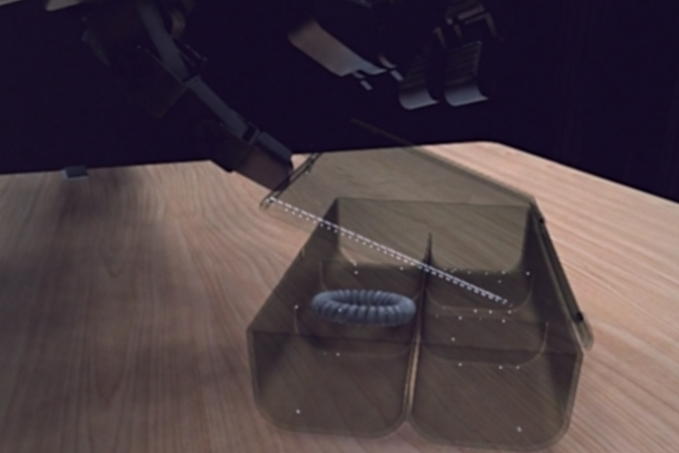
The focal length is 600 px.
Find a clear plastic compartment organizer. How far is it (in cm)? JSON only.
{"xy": [444, 249], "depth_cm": 22.4}
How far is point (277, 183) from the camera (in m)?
0.286
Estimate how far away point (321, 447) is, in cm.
23.3
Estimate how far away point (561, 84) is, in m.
1.547
